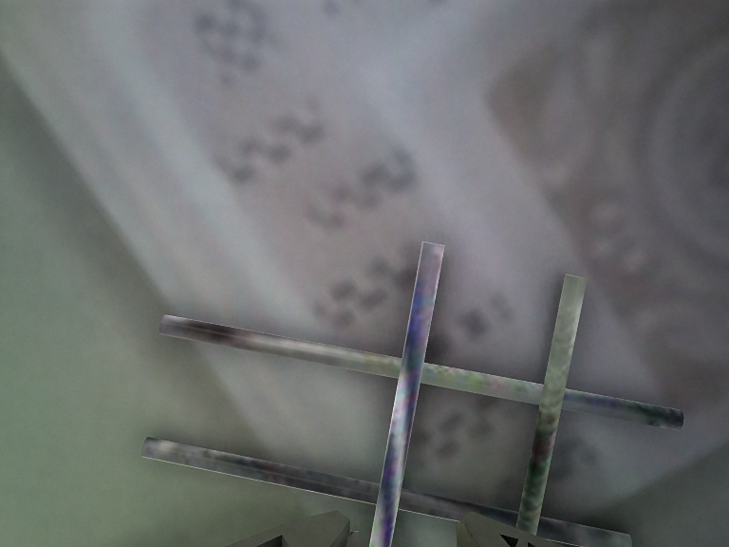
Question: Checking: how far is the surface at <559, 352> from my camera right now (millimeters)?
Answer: 142 millimeters

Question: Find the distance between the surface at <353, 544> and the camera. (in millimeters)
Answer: 113 millimeters

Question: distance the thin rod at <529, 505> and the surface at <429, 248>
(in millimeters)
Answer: 60 millimeters

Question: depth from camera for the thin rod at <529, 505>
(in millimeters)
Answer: 147 millimeters

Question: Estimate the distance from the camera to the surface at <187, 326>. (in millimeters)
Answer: 152 millimeters

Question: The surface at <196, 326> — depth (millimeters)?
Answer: 152 millimeters

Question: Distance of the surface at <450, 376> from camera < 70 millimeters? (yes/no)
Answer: no

